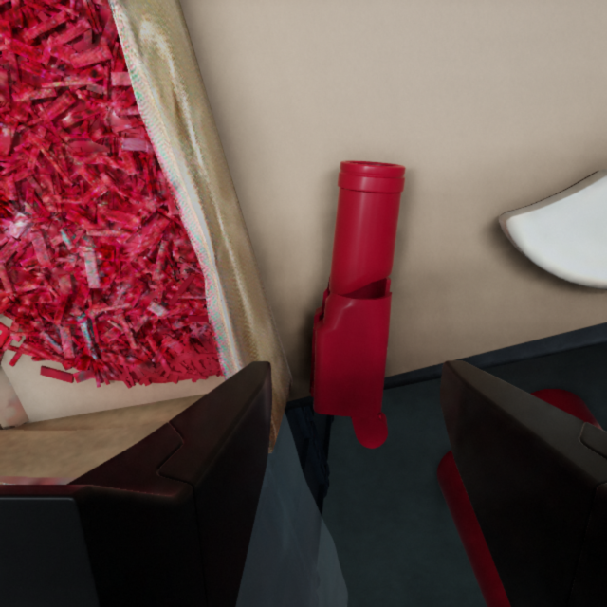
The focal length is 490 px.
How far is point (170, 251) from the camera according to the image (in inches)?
8.83

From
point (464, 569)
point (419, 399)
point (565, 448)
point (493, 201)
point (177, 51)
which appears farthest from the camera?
point (464, 569)

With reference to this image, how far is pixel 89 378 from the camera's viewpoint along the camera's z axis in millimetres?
252

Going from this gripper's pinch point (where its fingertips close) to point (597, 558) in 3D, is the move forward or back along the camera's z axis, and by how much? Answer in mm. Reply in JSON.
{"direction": "back", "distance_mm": 53}

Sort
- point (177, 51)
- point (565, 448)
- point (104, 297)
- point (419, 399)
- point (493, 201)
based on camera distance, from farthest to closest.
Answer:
point (419, 399) > point (104, 297) > point (493, 201) > point (177, 51) > point (565, 448)

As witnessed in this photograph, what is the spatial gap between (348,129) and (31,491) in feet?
0.641

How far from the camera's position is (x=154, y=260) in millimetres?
227

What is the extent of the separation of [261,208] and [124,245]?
0.213ft

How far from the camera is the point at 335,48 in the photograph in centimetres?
19.7

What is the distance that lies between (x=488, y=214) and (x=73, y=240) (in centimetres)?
18.4

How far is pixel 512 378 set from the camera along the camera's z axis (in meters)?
1.082

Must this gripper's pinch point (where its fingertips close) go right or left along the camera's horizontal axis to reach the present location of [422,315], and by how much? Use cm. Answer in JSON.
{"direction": "right", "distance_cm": 4.4}

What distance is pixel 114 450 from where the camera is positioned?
8.76 inches

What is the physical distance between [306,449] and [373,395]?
662mm

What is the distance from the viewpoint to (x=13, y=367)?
0.848 ft

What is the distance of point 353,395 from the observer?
21.7 centimetres

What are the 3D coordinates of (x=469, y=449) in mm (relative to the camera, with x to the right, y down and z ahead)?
(31, 27, 92)

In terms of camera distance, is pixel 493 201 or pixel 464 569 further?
pixel 464 569

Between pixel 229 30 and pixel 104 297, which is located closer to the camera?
pixel 229 30

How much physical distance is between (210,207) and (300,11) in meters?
0.088

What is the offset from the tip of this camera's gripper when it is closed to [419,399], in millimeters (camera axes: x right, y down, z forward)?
(253, 201, 1012)

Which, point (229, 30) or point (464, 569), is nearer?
point (229, 30)

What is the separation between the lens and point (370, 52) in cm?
19.7

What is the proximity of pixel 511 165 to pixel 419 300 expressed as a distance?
68mm

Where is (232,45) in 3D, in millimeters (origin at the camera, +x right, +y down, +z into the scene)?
(-29, -105, 201)

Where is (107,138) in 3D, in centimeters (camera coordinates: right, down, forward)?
(-8.3, -7.0, 20.8)

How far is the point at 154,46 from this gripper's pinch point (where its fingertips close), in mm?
131
